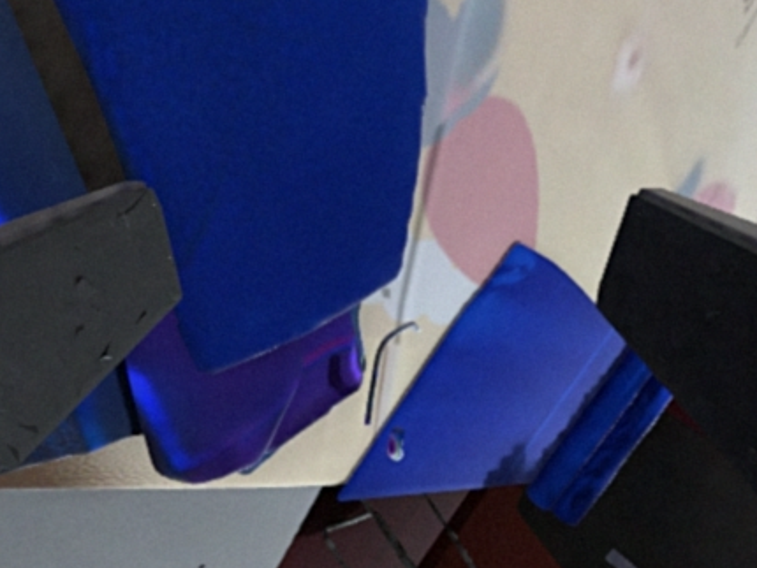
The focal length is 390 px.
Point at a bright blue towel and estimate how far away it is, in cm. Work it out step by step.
Location: (532, 361)
Opposite edges: (426, 492), (579, 286)
Span in the image = sqrt((579 - 426)^2 + (492 - 286)^2) = 257 px
Physical span: about 29.7 cm
Depth = focal length * physical span / span in the image = 390 * 29.7 / 257 = 45.1 cm
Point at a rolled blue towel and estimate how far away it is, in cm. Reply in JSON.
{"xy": [618, 449], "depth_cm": 63.0}
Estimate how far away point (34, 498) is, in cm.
44.8
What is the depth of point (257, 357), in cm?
19.8
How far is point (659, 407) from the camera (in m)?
0.627
